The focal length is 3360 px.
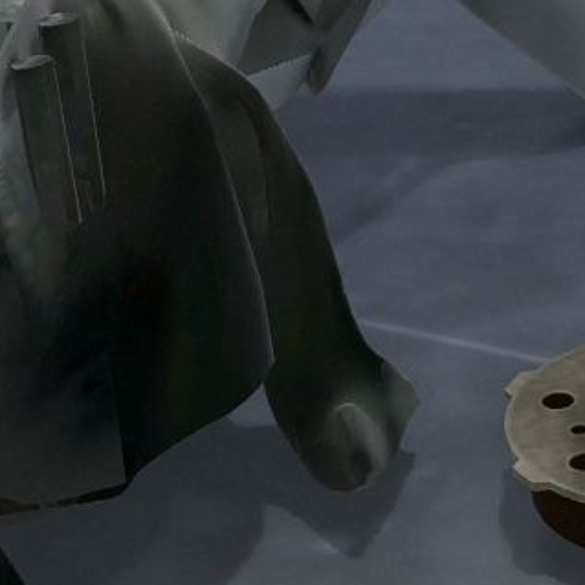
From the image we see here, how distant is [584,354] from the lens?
3.272 feet

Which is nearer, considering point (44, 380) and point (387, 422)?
point (44, 380)

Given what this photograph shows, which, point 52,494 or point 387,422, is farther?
point 387,422

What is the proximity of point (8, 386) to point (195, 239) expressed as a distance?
64 millimetres

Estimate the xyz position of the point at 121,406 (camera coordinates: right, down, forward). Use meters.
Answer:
(-0.046, 0.031, 0.907)

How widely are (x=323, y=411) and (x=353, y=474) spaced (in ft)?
0.076

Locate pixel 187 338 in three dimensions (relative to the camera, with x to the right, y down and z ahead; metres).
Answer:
(-0.029, 0.013, 0.916)

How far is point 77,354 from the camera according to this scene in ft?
2.938

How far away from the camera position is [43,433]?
908 millimetres

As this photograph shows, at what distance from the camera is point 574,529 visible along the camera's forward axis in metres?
0.949

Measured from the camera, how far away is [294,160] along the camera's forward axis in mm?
962

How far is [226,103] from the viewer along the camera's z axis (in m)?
0.932

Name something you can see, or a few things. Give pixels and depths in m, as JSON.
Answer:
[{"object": "grey engine case", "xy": [50, 153], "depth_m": 0.870}]

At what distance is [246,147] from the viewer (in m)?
0.937

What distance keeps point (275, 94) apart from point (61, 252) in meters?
0.230

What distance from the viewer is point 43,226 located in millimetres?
882

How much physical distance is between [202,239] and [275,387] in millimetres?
80
